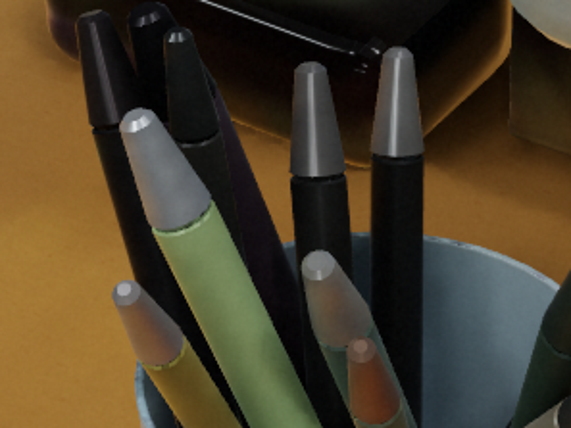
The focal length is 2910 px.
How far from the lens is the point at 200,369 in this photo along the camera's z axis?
407 mm

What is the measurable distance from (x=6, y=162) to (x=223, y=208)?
0.207 meters

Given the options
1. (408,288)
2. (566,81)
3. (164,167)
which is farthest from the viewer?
(566,81)

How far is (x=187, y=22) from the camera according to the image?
0.650 meters

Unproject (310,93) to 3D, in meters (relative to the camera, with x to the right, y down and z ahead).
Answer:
(0.004, -0.019, 0.455)

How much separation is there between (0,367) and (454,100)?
0.131m

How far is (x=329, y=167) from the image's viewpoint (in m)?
0.456

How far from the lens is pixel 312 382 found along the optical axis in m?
0.466

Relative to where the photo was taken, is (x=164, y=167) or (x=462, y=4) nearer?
(x=164, y=167)

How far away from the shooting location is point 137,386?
1.507 ft

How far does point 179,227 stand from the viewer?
0.423 metres

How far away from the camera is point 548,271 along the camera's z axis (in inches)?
24.36

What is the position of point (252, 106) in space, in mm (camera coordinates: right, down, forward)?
(-7, -24, 653)

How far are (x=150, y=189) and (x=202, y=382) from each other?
31mm

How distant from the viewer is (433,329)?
0.497 meters

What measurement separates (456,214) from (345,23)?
0.048m

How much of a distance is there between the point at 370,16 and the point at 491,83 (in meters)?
0.052

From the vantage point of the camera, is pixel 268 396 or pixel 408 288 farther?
pixel 408 288

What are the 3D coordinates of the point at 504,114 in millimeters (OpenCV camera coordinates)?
(50, -23, 666)

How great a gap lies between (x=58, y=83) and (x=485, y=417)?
0.209 m

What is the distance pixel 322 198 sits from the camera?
0.457 meters

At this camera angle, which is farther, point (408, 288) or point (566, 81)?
point (566, 81)

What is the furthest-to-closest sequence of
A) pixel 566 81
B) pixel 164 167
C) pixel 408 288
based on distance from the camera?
pixel 566 81 > pixel 408 288 > pixel 164 167
